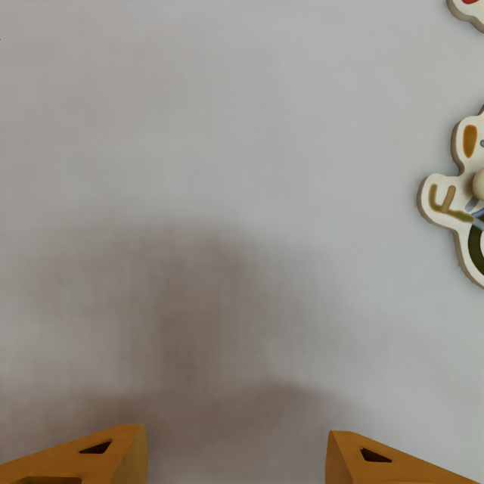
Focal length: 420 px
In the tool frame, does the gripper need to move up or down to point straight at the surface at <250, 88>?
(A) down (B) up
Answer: B
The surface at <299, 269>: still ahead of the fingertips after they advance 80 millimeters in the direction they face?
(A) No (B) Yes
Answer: A
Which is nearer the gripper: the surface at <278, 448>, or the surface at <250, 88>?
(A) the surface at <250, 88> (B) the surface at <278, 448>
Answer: B
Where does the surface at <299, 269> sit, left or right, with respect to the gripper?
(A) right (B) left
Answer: A
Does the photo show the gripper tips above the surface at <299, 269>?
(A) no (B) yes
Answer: A
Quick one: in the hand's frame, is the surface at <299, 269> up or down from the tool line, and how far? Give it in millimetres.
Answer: up by 15 millimeters
